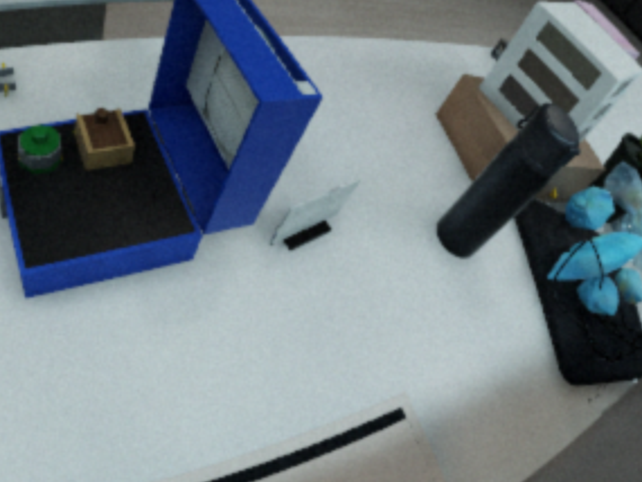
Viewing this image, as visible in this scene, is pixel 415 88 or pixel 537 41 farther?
pixel 415 88

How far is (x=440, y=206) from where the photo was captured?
2.272 feet

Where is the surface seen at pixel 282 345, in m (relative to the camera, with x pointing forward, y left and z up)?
(0.492, 0.035, -0.100)

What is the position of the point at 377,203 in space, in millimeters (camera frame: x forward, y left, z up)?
(646, -71, 45)

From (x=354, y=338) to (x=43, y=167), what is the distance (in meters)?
0.35

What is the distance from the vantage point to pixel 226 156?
0.48 m

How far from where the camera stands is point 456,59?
3.141 ft

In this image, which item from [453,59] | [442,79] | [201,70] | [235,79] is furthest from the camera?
[453,59]

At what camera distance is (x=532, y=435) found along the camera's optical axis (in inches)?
21.72

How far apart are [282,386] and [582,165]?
57.6 cm

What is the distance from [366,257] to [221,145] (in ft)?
0.69

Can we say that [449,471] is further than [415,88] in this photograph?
No

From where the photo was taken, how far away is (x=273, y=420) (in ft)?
1.47

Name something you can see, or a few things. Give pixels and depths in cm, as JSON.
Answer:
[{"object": "case", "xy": [73, 237], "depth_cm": 41.2}]

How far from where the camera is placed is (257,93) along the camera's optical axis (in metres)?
0.35

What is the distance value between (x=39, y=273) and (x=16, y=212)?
0.06 metres

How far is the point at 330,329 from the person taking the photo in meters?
0.52

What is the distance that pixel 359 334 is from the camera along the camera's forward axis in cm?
53.3
